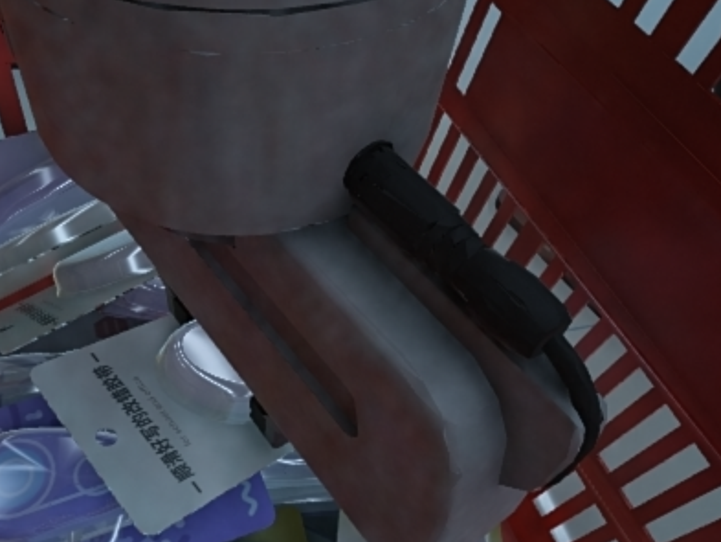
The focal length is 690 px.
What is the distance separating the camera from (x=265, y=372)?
0.170 m

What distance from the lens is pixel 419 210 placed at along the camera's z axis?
119 mm

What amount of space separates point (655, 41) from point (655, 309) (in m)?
0.081

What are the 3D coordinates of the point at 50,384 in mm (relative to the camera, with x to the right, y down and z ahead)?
(-104, 38, 217)

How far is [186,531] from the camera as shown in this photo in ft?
0.716

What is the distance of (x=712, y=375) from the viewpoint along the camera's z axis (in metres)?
0.217

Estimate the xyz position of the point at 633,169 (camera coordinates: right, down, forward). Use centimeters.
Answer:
(8.5, -3.1, 23.3)

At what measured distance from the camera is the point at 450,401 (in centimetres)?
11.8

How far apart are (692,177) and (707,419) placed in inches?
2.85

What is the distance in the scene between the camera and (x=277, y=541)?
0.832 ft

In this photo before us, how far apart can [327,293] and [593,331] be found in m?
0.159

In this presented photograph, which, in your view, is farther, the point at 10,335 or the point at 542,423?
the point at 10,335

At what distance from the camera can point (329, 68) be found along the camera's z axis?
10.6cm

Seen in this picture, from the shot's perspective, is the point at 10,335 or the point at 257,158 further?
the point at 10,335

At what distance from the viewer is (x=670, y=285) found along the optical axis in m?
0.226

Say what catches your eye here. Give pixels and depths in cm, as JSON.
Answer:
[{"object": "white card package", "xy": [155, 364], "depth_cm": 23.9}, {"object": "red plastic basket", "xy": [617, 171], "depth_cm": 23.8}]
